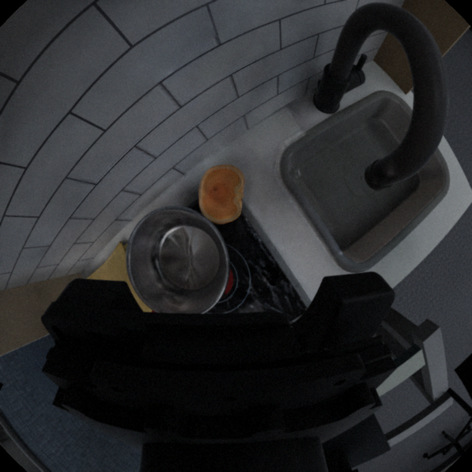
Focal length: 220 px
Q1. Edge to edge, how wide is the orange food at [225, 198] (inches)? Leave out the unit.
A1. 1.9

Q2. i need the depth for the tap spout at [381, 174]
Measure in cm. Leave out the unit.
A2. 13.3

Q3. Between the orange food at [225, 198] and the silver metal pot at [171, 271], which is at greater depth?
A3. silver metal pot

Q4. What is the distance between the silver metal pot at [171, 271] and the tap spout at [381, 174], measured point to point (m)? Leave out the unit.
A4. 0.251

